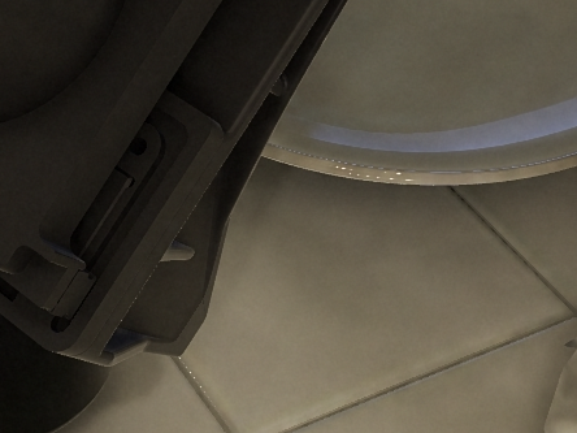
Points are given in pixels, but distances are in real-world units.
The straight-line distance between the point at <202, 90> and the point at <447, 176> is 16 centimeters.
The photo places the point at <322, 206> at a depth of 46 centimeters.
In camera coordinates, the point at <29, 57> has a depth of 24 centimeters.
